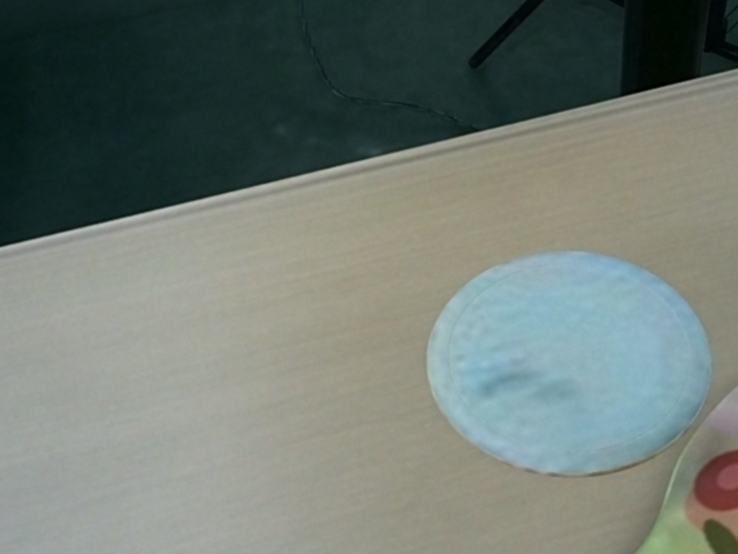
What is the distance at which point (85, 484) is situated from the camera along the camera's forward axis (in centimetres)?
31.5

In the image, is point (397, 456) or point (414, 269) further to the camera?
point (414, 269)

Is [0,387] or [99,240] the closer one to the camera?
[0,387]

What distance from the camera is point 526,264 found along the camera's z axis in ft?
1.141

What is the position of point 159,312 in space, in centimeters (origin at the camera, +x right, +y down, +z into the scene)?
(-6.1, 1.0, 35.3)

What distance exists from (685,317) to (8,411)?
0.621 feet

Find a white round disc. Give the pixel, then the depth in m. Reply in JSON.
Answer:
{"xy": [597, 339], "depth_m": 0.327}

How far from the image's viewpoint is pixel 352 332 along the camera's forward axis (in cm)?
34.0

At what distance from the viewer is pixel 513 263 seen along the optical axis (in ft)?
1.144

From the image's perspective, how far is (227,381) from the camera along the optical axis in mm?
333

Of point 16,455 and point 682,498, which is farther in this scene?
point 16,455

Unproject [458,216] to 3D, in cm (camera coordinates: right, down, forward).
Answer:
(2.8, -1.9, 36.7)

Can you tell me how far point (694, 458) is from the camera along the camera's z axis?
278 mm

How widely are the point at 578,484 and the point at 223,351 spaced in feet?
0.352

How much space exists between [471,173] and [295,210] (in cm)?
5.7

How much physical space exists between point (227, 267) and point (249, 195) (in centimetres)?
3.1

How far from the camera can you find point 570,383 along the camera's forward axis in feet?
1.043

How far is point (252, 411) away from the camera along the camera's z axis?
32.6 cm
